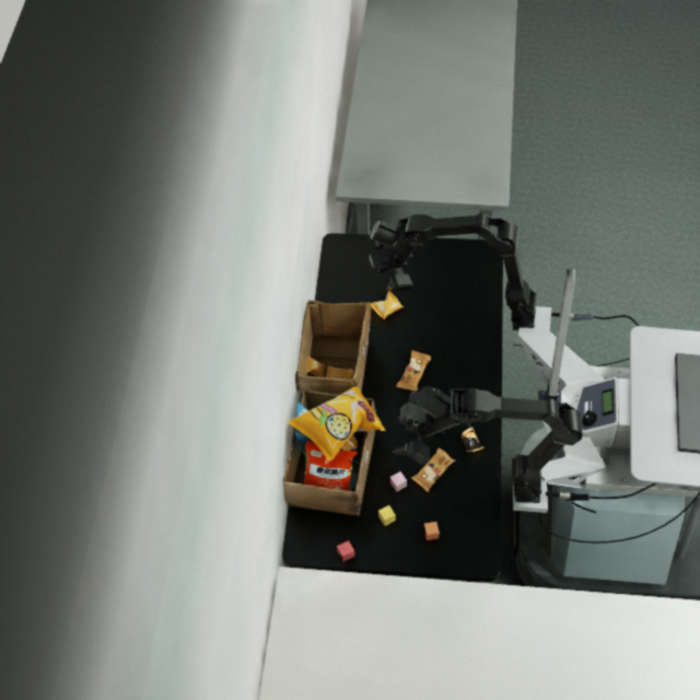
- range the large chips bag at (339,422) to point (237,47): 1.21 metres
- range the brown cardboard box at (339,323) to point (558,471): 0.80 metres
- range point (665,382) to point (212,343): 1.62 metres
- range point (493,11) to point (529,509): 2.14 metres
- depth of the large chips bag at (339,422): 3.07 metres
- depth reading for the brown cardboard box at (339,323): 3.44 metres
- depth at point (237,47): 2.15 metres
